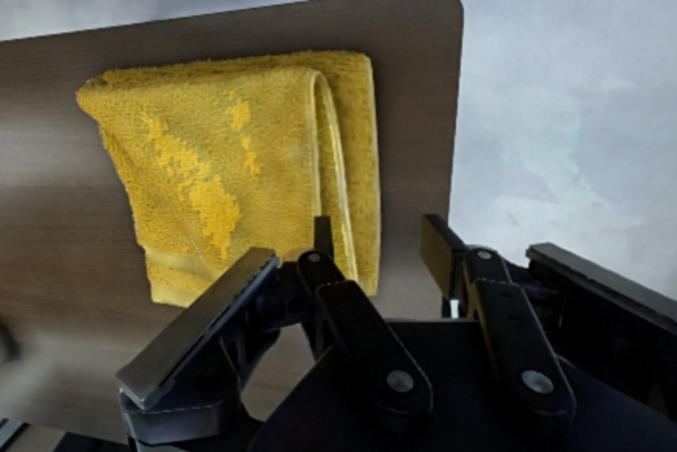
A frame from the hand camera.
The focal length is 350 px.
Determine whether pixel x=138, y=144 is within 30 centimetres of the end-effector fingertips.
Yes.
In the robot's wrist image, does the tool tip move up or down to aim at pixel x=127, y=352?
down
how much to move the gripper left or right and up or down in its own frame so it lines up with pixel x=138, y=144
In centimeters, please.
12.9 to the left / 3.4 up
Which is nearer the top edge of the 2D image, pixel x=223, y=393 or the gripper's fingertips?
The gripper's fingertips.
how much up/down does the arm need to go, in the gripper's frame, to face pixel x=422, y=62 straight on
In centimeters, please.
7.8 up
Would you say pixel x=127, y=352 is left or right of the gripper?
left
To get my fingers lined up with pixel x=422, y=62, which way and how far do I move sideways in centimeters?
2.8 to the right
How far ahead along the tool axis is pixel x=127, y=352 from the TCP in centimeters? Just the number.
12.3
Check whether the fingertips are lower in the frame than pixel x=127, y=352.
No.
